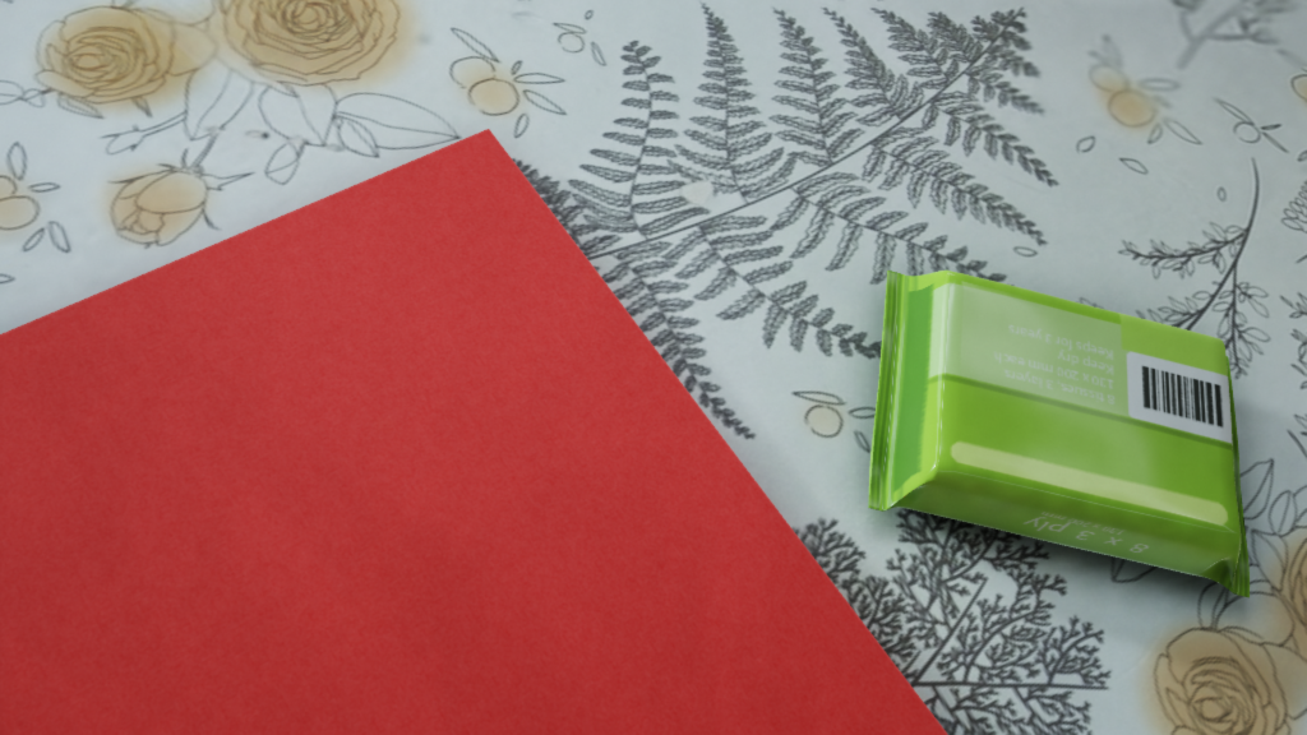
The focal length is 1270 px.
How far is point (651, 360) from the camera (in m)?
0.247
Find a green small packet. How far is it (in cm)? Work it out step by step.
Position in the image: (948, 434)
Opposite edges: (878, 382), (1239, 467)
Span in the image = sqrt((1239 - 878)**2 + (467 - 382)**2) = 371 px
True span ~ 7.0 cm
Depth = focal length * true span / span in the image = 1270 * 7.0 / 371 = 24.0 cm
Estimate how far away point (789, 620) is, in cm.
22.6
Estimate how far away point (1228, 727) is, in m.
0.236
